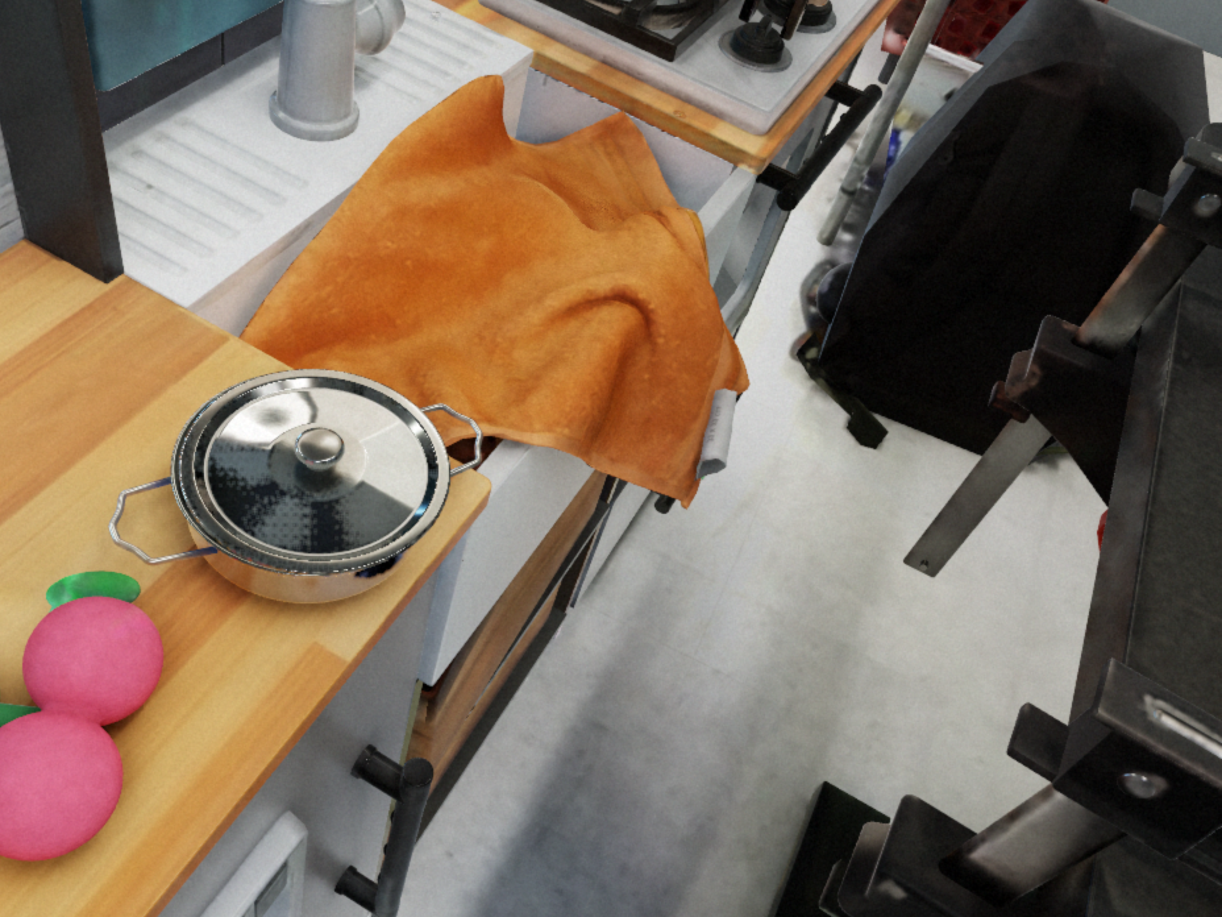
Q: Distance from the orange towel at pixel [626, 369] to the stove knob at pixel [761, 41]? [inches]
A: Approx. 11 inches.
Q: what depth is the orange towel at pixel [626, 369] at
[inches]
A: Approx. 23 inches.
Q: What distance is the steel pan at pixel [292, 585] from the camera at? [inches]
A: Approx. 15 inches.
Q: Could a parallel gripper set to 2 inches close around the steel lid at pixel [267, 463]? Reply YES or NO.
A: NO.
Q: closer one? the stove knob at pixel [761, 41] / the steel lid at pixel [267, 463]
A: The steel lid.
